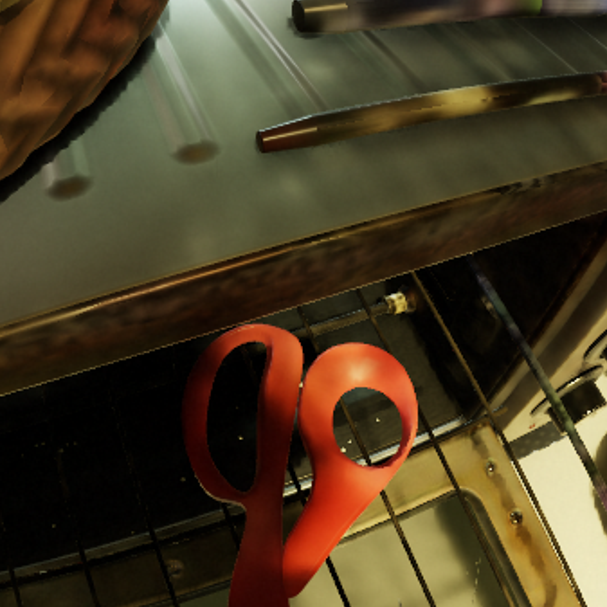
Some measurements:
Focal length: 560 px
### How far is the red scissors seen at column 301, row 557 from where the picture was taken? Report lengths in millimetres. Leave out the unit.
167

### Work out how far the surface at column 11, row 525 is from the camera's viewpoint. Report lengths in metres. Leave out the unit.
0.23

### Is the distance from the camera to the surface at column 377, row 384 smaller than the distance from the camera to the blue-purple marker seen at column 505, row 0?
nope

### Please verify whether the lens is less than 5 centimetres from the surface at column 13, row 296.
nope

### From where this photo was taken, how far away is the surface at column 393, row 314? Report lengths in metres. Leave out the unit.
0.31

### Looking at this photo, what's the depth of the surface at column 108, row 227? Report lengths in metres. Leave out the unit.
0.10

